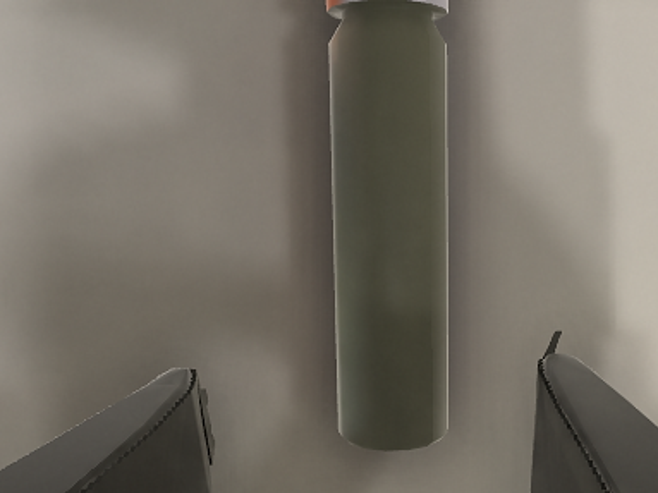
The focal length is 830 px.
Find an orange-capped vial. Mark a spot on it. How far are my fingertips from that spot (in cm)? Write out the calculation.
Where the fingertips would meet: pixel (372, 404), depth ≈ 9.4 cm
Orange-capped vial: pixel (397, 100), depth ≈ 9.7 cm
Forward = object depth - fingertip depth = 9.7 - 9.4 = 0.3 cm
Right of the fingertips ≈ 0.3 cm
Down from the fingertips ≈ -3.5 cm
Total distance = √(forward² + right² + down²) = √(0.3² + 0.3² + (-3.5)²) = 3.5 cm
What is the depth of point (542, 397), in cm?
8.3
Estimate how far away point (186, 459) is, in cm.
8.3
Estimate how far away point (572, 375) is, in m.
0.081
